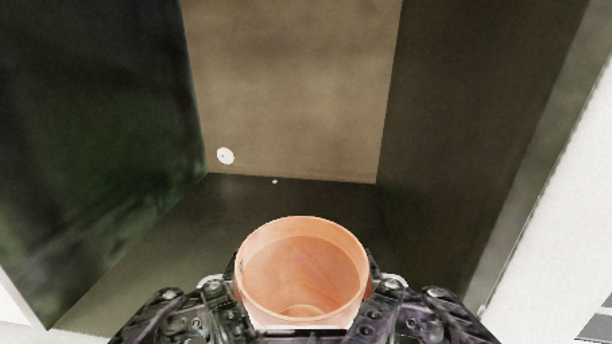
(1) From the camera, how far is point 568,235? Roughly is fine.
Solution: Roughly 12 cm.
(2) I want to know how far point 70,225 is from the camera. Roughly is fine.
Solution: Roughly 21 cm.
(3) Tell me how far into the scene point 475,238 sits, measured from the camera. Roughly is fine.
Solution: Roughly 13 cm.
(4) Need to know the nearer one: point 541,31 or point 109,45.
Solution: Point 541,31.
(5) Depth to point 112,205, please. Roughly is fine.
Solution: Roughly 25 cm.
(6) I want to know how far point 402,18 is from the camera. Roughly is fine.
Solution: Roughly 29 cm.
